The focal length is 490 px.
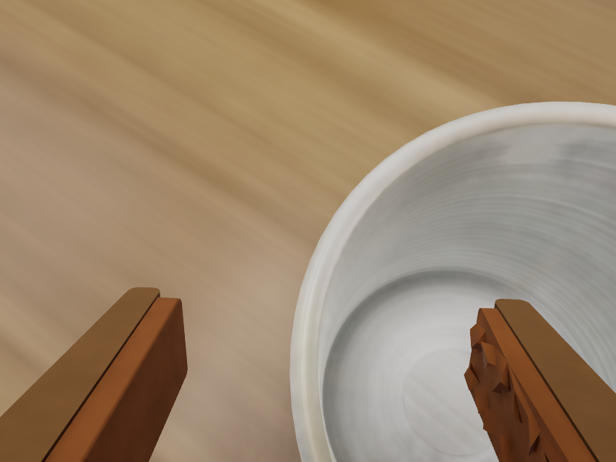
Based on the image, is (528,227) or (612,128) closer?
(612,128)

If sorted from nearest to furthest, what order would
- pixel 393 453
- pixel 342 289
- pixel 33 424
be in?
pixel 33 424
pixel 342 289
pixel 393 453

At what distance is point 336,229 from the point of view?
7.6 cm

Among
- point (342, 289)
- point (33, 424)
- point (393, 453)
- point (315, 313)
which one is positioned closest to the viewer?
point (33, 424)

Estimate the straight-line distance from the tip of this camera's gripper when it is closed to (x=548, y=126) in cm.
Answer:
5.4

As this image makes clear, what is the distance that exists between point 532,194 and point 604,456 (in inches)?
3.03

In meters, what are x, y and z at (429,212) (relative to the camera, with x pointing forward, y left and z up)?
(0.111, -0.027, 0.004)

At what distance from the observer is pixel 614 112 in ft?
0.27

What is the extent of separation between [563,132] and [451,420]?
0.10m

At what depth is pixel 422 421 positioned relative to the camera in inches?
5.80

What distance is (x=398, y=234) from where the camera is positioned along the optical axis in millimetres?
115

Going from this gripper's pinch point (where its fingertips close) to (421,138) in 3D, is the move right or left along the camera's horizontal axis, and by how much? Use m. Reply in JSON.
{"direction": "right", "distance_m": 0.017}

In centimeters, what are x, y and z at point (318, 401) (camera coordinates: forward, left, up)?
(6.8, -0.1, -2.4)

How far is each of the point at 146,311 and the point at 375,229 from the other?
0.05m

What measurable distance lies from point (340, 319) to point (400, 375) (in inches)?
1.23

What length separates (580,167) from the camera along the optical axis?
0.311 ft

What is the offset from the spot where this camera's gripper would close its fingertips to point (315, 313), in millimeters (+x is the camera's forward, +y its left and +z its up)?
(5, 1, 3)

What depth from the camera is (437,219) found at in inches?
4.63

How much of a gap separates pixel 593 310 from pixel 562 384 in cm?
10.1

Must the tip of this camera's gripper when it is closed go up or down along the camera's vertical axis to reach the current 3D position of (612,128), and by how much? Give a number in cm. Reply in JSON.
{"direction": "up", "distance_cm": 3.2}

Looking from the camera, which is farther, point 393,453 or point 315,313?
point 393,453

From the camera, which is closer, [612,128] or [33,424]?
[33,424]

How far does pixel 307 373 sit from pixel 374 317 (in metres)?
0.09

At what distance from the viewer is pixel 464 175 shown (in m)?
0.10

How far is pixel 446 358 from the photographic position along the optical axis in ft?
0.51

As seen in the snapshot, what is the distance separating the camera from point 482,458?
0.14m

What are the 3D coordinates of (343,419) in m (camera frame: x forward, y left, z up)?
(0.148, -0.011, -0.057)
